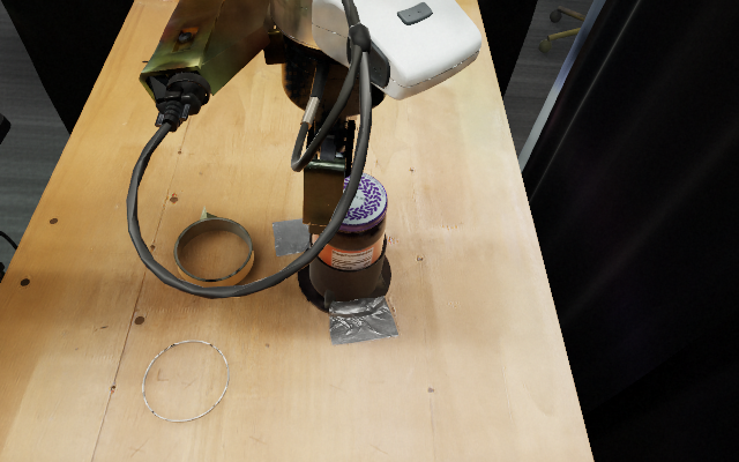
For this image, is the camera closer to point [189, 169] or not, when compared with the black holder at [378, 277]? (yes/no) no
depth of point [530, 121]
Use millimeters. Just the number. 2056
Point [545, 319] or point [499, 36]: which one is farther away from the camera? point [499, 36]
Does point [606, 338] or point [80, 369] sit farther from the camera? point [606, 338]
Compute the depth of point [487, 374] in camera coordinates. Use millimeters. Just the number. 514
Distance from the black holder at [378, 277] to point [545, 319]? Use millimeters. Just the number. 191
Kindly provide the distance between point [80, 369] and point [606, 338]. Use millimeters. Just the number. 782
